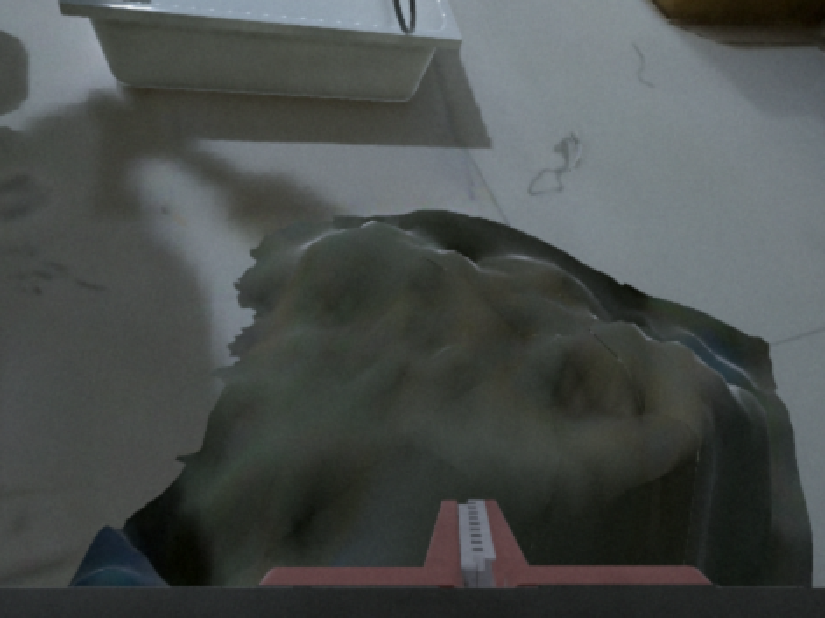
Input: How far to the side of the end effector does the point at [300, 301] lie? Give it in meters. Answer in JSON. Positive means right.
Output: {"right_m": -0.079}
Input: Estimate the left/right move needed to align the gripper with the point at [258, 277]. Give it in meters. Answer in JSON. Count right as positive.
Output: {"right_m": -0.107}
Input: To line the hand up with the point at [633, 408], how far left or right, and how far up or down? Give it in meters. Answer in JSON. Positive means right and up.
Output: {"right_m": 0.065, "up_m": 0.021}
